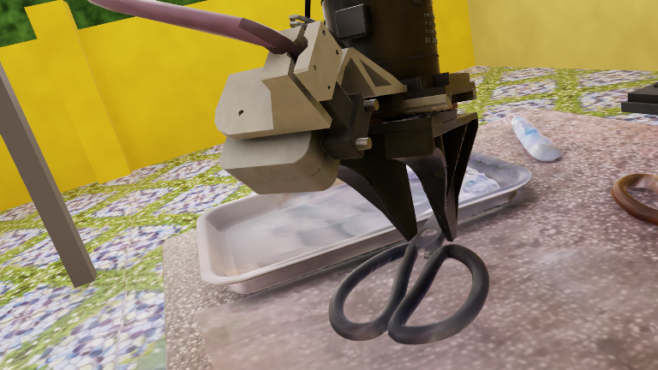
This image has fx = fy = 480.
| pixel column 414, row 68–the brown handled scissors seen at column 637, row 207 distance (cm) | 22.9 |
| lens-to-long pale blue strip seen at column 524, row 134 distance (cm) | 55.3 |
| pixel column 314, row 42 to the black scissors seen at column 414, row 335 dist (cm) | 14.2 |
